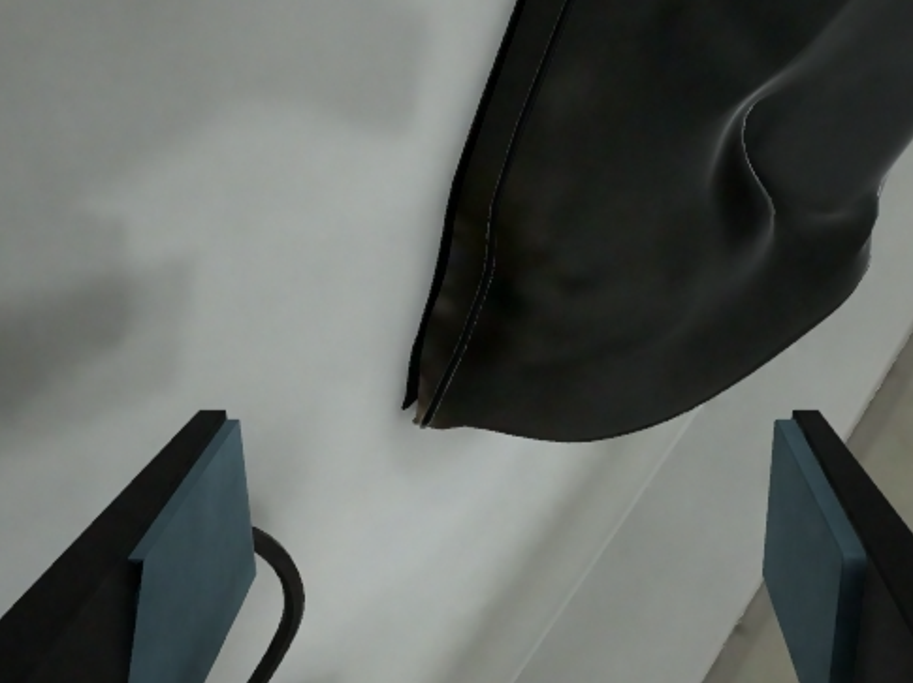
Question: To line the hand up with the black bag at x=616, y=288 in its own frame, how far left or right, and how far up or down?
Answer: The sideways and vertical offset from the gripper's axis to the black bag at x=616, y=288 is 2.6 centimetres right and 1.1 centimetres down.

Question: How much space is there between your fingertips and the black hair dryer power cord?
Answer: 11.8 centimetres.

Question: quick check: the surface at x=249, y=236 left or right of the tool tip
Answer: The surface at x=249, y=236? left.

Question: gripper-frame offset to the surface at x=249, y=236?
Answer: The fingertips will meet the surface at x=249, y=236 after a gripper-frame move of 5.9 centimetres left, 2.4 centimetres up and 7.0 centimetres forward.

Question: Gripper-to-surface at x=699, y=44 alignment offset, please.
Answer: 4.5 centimetres right and 6.1 centimetres up in the gripper's own frame.

